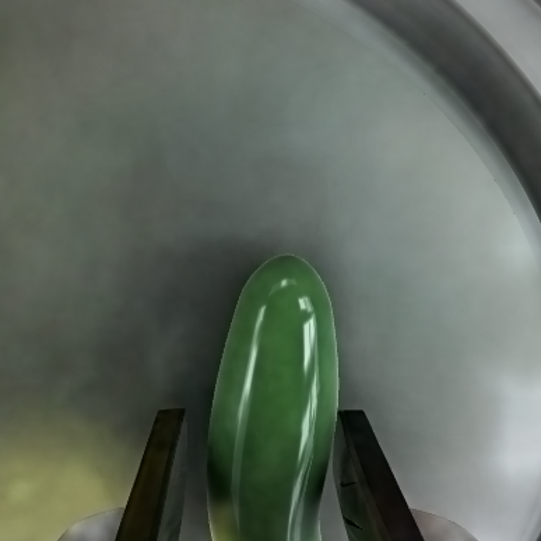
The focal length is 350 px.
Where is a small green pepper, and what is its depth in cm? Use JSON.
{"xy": [281, 306], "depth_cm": 7.0}
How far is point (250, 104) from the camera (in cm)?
8.0
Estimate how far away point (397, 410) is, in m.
0.102
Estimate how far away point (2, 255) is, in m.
0.089
